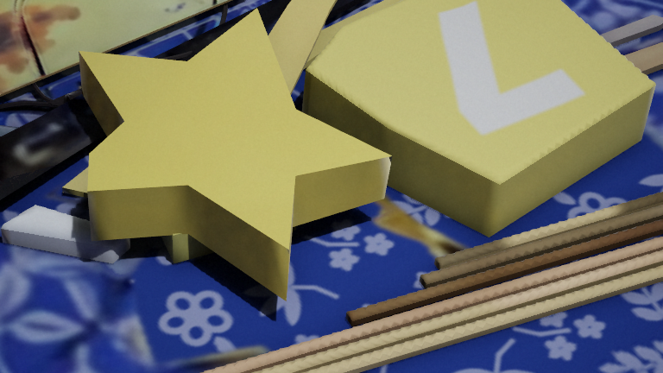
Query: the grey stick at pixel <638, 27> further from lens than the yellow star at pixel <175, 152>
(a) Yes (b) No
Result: (a)
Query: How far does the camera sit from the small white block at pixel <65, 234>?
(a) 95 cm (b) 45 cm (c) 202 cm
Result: (b)
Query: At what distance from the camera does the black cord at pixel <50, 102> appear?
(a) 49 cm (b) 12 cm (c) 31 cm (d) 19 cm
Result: (a)
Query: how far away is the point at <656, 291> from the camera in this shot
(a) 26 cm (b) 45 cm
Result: (b)
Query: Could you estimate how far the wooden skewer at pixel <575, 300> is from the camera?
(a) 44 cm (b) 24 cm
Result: (a)
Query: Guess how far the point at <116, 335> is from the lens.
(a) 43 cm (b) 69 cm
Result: (a)
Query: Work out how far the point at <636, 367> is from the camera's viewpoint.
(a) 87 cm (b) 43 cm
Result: (b)
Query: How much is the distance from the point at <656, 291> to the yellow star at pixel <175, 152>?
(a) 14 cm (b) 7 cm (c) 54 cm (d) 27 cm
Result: (a)
